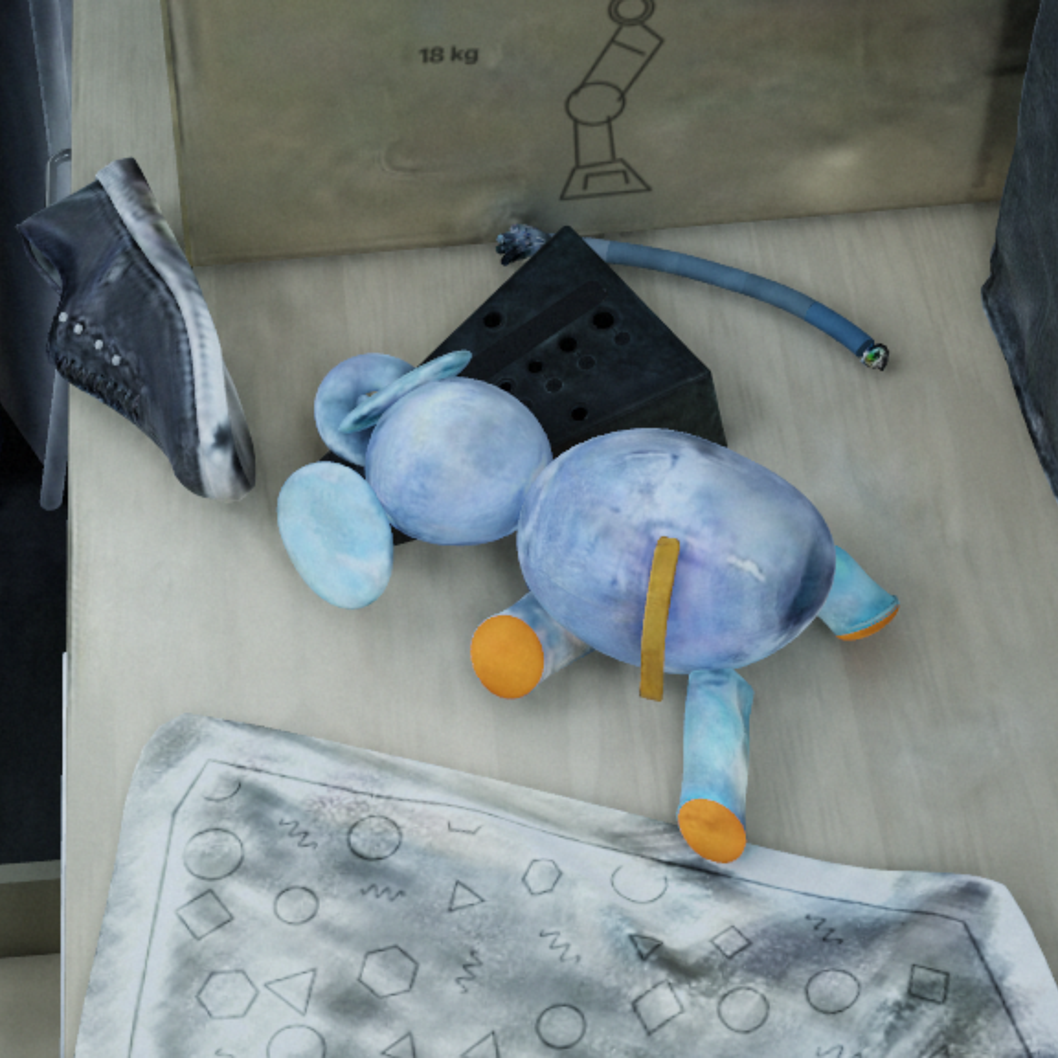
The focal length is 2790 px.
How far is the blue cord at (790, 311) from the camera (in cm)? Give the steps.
Physical span ≈ 16.6 cm
Edges: (612, 240), (888, 350)
Span in pixels = √((888 − 612)² + (350 − 240)²) = 297 px
Distance from the camera = focal length × physical span / span in pixels = 2790 × 16.6 / 297 = 155.9 cm
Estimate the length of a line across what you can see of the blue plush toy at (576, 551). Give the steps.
Physical span ≈ 15.2 cm
Edges: (485, 686), (659, 430)
Span in pixels = √((659 − 485)² + (686 − 430)²) = 310 px
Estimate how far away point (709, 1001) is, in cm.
122.7
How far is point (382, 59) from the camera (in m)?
1.426
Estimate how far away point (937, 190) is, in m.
1.536
